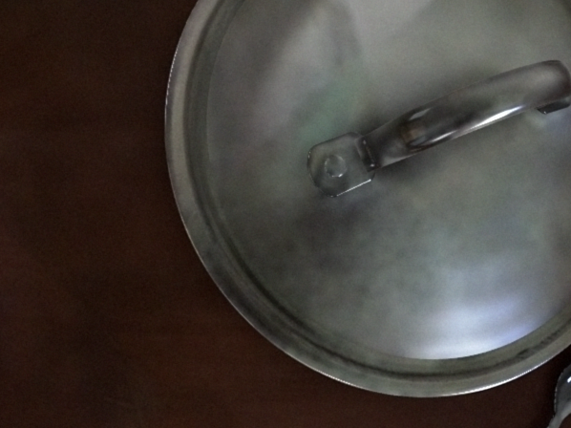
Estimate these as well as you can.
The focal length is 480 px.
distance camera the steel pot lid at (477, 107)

About 4.4 inches from the camera.

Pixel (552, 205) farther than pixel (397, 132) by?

Approximately 1.3 inches.

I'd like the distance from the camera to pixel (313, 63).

6.1 inches, roughly.

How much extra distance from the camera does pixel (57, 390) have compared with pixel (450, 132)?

My estimate is 3.2 inches.

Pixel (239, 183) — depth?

I'd estimate 6.2 inches.

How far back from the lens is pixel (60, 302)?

Estimated at 7.7 inches.

